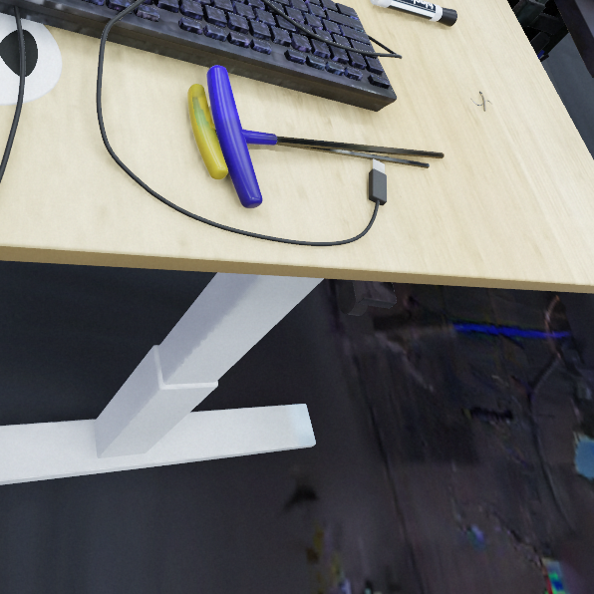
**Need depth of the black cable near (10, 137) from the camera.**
Approx. 36.6 cm.

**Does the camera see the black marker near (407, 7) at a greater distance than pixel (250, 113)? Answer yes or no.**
Yes.

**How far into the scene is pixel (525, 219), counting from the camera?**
Approx. 61.5 cm.

